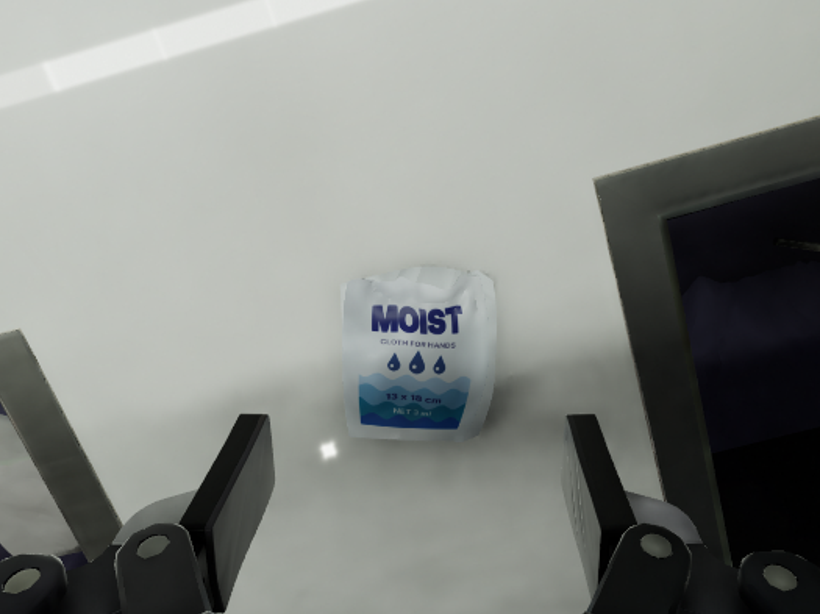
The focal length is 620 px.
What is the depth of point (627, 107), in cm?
17.4
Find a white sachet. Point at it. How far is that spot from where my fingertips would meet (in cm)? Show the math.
Where the fingertips would meet: at (419, 425), depth ≈ 16.1 cm
White sachet: at (422, 324), depth ≈ 18.6 cm
Ahead = object depth - fingertip depth = 18.6 - 16.1 = 2.5 cm
Right of the fingertips ≈ 0.0 cm
Down from the fingertips ≈ -2.2 cm
Distance = sqrt(ahead^2 + right^2 + down^2) = sqrt(2.5^2 + 0.0^2 + (-2.2)^2) = 3.3 cm
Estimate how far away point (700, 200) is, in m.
0.181
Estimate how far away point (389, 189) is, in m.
0.181
